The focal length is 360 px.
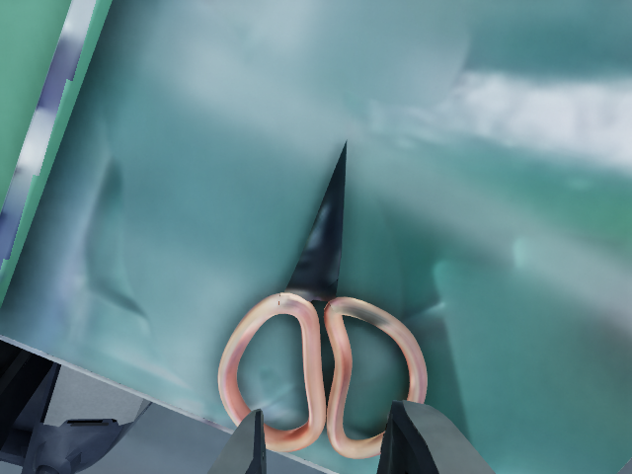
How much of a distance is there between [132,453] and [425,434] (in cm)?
134.9

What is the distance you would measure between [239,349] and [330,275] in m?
0.047

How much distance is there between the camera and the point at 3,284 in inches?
4.84

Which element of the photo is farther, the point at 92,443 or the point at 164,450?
the point at 164,450

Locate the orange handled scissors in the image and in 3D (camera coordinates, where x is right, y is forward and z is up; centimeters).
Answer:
(316,267), at (0.0, 13.7, -1.2)

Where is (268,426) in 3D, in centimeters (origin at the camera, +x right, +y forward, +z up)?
(-2.1, 15.8, -8.4)

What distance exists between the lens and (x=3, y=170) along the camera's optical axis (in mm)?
130

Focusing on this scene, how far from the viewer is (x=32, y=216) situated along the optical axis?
0.119 metres

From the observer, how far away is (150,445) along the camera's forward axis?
109.6 cm

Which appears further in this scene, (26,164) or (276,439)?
(276,439)

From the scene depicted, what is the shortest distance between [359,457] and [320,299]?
0.246 ft

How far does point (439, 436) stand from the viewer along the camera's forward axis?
0.070 metres

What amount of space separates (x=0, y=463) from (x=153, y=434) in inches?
19.89

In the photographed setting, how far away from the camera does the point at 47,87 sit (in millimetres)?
104

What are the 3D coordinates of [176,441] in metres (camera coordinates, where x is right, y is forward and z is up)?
(-0.429, 1.092, -0.629)

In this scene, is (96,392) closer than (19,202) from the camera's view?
No

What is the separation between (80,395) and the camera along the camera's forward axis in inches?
24.49

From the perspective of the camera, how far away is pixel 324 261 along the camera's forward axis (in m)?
0.136
